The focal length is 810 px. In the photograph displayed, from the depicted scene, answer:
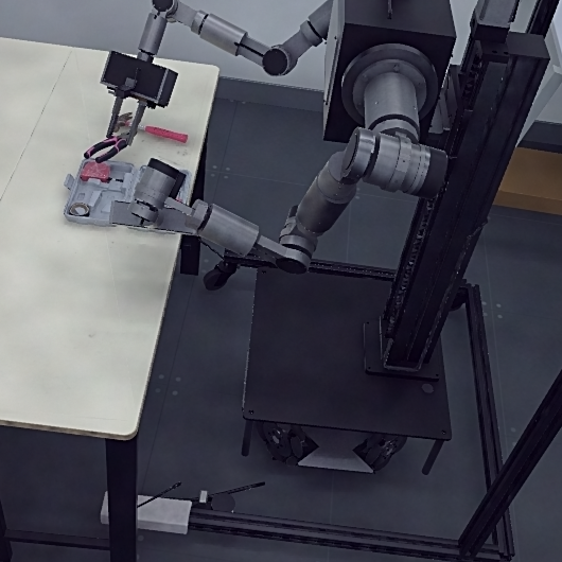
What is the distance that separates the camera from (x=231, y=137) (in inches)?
124.90

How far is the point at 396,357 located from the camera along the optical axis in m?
1.979

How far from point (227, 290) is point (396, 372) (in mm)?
787

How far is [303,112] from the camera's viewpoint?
10.967 ft

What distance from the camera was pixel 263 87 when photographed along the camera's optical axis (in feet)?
10.803

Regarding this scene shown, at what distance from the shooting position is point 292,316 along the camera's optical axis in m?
2.114

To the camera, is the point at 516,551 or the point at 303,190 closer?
the point at 516,551

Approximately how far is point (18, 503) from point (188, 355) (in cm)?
63.7

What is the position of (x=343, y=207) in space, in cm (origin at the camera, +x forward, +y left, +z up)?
(126.1, -9.7, 11.5)

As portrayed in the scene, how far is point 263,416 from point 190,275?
33.81 inches

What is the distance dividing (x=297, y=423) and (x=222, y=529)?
0.323m

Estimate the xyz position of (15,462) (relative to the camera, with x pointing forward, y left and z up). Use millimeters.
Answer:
(2105, 695, -476)

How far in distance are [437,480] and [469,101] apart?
1.165m

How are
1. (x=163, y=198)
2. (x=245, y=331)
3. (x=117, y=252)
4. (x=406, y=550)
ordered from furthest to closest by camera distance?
(x=245, y=331)
(x=406, y=550)
(x=117, y=252)
(x=163, y=198)

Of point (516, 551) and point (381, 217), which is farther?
point (381, 217)

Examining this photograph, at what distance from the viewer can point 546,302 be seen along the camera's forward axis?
8.986ft

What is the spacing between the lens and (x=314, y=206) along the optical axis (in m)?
1.274

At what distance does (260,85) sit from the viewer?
10.783 ft

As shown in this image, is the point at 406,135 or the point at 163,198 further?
the point at 163,198

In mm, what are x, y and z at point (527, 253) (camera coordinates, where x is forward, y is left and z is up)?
(2899, -888, 97)

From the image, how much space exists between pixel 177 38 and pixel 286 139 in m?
0.582

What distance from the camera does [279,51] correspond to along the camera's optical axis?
1776mm

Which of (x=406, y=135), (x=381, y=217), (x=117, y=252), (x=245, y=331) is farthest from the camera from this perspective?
(x=381, y=217)
